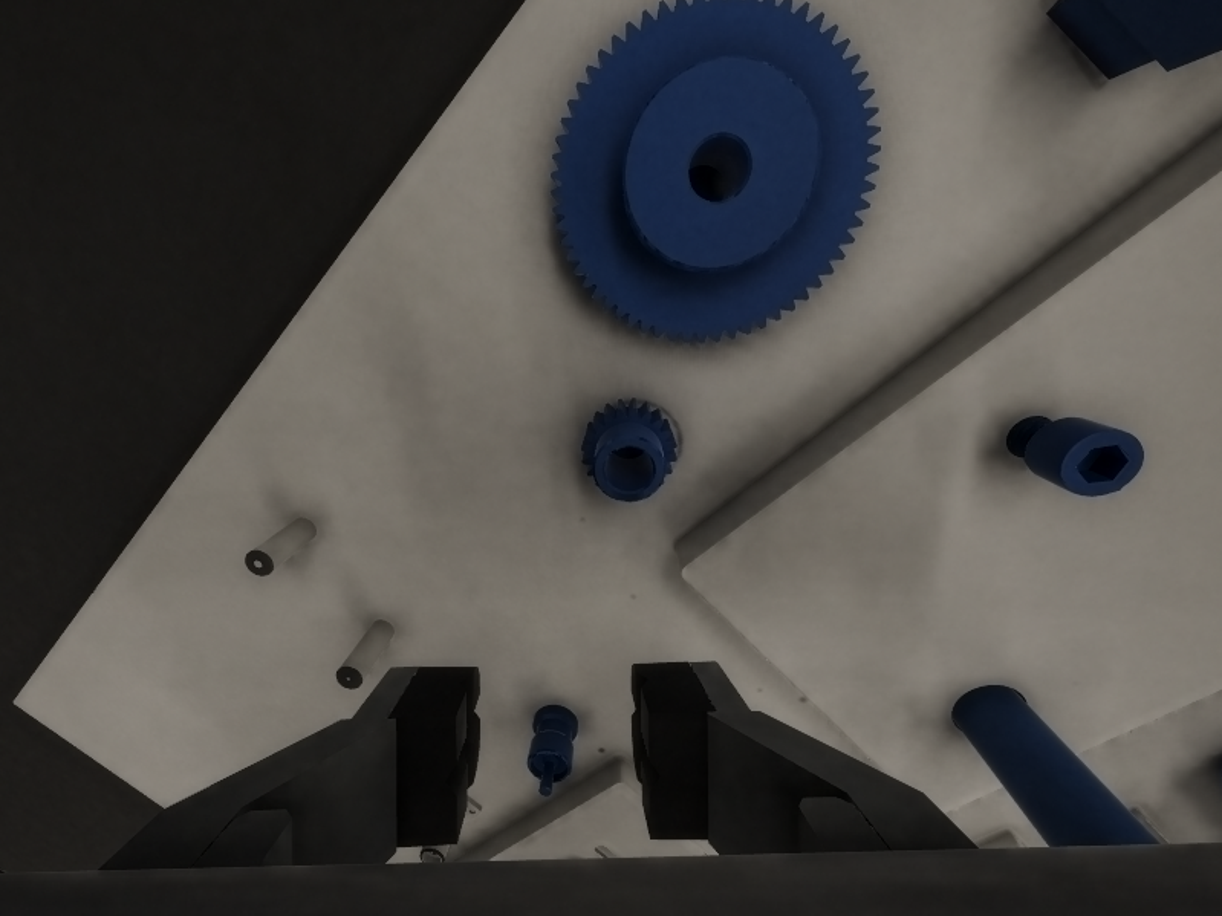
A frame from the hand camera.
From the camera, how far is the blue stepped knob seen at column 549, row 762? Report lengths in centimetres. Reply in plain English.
The camera is 13.5 centimeters from the blue stepped knob seen at column 549, row 762.

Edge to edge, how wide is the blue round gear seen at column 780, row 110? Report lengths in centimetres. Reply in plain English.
5.8 centimeters

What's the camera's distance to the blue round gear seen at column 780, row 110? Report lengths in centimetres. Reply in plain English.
Close to 7.7 centimeters.

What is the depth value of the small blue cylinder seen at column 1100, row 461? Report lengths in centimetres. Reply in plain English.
Depth: 8.4 centimeters.

